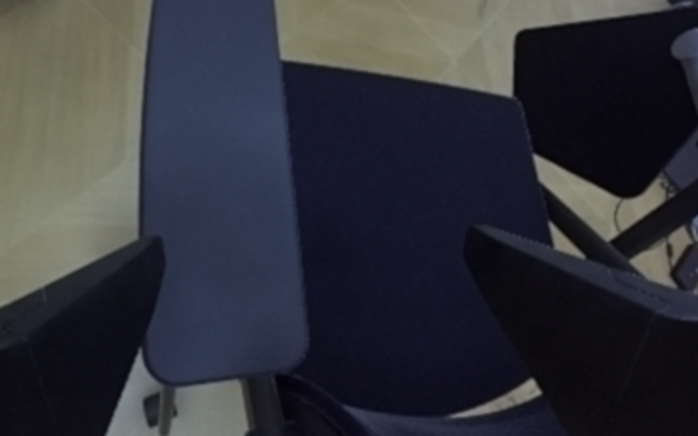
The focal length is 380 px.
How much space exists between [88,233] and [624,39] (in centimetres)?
95.0

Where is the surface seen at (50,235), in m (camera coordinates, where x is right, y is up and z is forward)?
(-0.582, -0.032, 0.662)

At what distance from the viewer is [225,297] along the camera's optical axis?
0.162 metres

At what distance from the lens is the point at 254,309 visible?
0.547ft

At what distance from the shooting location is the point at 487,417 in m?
0.377

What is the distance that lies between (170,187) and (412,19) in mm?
1318

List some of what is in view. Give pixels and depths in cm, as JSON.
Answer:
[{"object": "power brick", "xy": [679, 275], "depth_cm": 155.3}]

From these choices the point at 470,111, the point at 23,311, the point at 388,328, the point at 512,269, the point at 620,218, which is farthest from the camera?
the point at 620,218

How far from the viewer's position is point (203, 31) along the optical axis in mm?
183

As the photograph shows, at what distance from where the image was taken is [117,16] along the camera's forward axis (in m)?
0.804

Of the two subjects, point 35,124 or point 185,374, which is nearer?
point 185,374

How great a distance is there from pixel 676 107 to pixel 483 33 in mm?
1037

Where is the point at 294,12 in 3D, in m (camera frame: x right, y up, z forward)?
(-0.170, 0.598, 1.052)

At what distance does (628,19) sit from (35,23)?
108.9 cm

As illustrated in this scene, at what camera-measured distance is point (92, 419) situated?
6.9 cm

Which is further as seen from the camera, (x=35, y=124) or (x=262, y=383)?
(x=35, y=124)

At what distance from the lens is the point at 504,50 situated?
57.40 inches

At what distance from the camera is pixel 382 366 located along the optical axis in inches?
16.16
